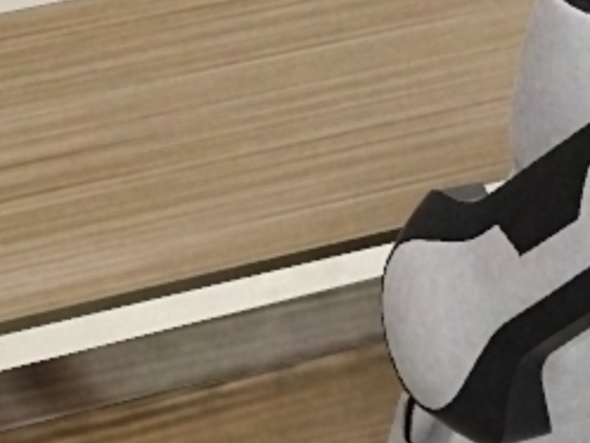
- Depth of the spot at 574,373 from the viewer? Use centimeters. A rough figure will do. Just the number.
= 139
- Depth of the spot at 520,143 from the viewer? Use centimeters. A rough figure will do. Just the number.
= 151
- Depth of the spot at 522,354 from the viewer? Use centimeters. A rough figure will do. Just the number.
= 136
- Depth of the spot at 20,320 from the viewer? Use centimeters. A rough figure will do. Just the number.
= 157
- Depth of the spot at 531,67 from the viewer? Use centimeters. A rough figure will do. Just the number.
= 148
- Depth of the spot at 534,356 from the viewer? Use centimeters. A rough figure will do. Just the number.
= 137
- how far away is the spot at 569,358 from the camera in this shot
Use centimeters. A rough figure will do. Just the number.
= 138
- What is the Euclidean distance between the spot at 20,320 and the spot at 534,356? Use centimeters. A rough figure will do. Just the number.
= 28
